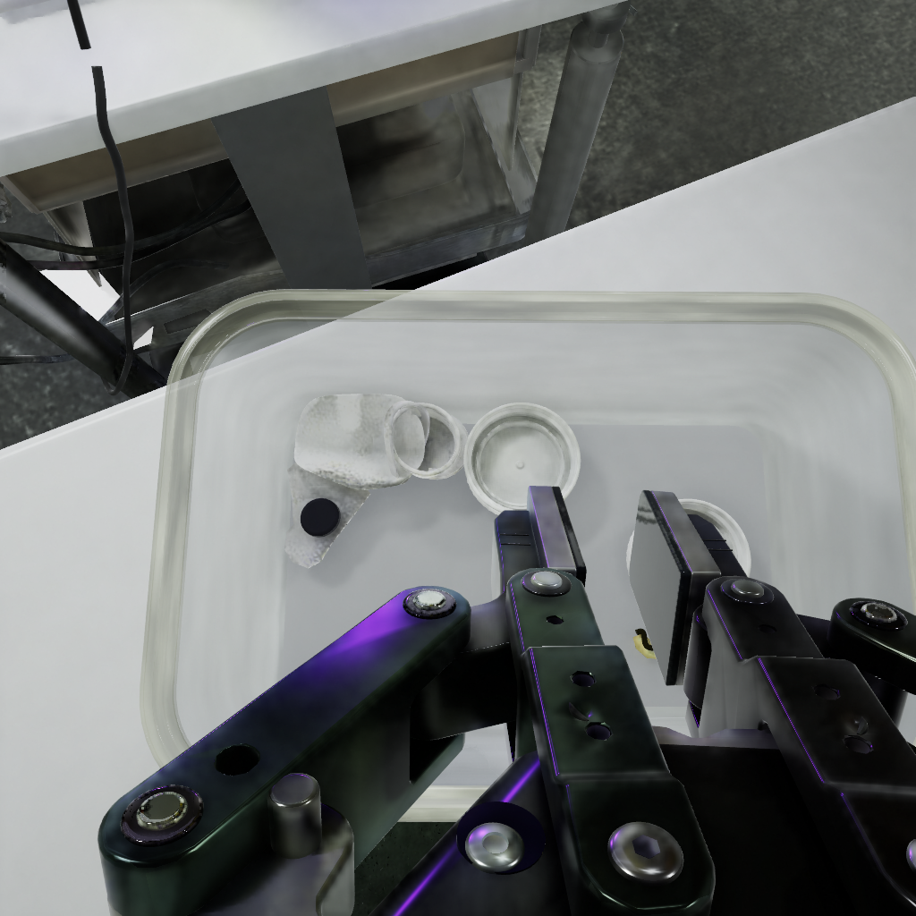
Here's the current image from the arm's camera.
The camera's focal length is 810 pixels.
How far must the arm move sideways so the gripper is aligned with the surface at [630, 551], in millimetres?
Right: 18 millimetres.
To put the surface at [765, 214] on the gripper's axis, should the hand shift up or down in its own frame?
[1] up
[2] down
[1] up
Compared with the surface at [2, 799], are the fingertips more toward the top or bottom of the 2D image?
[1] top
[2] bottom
[1] top
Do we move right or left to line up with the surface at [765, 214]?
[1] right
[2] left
[1] right
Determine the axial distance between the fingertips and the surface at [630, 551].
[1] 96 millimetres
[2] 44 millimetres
[2] 44 millimetres
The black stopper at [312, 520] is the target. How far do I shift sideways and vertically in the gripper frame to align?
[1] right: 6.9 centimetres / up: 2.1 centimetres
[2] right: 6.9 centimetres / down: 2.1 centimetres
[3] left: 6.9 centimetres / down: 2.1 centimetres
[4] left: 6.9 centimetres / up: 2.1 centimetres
[3] left: 6.9 centimetres / down: 2.1 centimetres
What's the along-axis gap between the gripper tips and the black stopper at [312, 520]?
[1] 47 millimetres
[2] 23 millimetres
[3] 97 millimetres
[1] 47 millimetres
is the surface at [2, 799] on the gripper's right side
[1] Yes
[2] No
[2] No
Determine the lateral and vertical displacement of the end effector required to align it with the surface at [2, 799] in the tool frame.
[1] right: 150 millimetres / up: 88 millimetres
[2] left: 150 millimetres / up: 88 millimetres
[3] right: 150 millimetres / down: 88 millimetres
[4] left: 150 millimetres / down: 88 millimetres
[4] left: 150 millimetres / down: 88 millimetres
